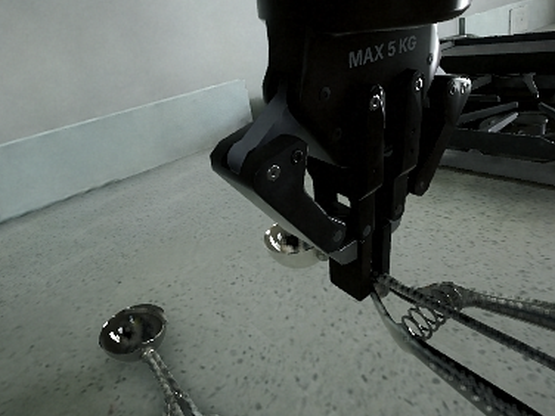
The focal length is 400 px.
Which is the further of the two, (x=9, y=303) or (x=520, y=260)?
(x=9, y=303)

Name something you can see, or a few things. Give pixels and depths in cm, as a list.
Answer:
- metal utensil [499, 406]: 12.0 cm
- metal scoop [139, 337]: 28.4 cm

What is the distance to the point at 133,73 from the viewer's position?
0.65 meters

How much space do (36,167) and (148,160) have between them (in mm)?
161

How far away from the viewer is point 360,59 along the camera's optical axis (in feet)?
0.45

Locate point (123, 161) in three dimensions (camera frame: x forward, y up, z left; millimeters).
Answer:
(651, 76, 247)

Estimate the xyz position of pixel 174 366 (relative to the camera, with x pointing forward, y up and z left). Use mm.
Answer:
(268, -102, 66)

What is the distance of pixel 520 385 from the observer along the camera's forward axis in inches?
8.29

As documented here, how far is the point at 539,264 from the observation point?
0.950ft

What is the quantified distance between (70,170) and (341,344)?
1.690 ft

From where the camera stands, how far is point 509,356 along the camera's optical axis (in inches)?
8.95

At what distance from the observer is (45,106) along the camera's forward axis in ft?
1.93

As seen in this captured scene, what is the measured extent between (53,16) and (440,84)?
0.59 m

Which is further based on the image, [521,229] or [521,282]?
[521,229]

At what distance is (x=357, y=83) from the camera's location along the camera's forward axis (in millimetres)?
140

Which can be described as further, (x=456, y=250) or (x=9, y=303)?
(x=9, y=303)

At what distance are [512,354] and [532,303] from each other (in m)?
0.10

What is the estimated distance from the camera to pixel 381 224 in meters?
0.19
